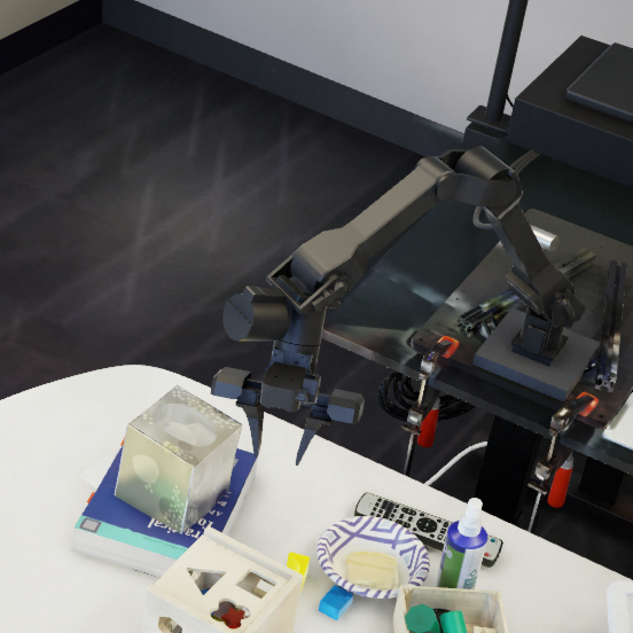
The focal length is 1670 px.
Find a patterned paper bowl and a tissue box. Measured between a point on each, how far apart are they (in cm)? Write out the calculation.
Patterned paper bowl: at (408, 569), depth ≈ 224.2 cm
Tissue box: at (193, 438), depth ≈ 216.5 cm
Offset across the image ≈ 33.8 cm
Depth offset = 224.2 - 216.5 = 7.7 cm
Distance = √(offset across the image² + depth offset²) = √(33.8² + 7.7²) = 34.7 cm
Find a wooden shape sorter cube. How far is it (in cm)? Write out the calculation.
Pixel: (206, 555)
Edge pixels: (145, 597), (296, 611)
Span in the image = √((296 - 145)² + (611 - 597)²) = 152 px
Physical span ≈ 19.2 cm
Distance from the camera = focal length · physical span / span in the image = 1670 · 19.2 / 152 = 210.9 cm
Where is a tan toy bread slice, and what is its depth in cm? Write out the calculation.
Pixel: (368, 564)
Edge pixels: (346, 567), (397, 572)
Span in the image = √((397 - 346)² + (572 - 567)²) = 51 px
Physical span ≈ 6.9 cm
Distance from the camera = focal length · physical span / span in the image = 1670 · 6.9 / 51 = 225.9 cm
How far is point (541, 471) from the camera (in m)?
2.299
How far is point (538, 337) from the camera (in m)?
2.335
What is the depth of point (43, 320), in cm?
386.0
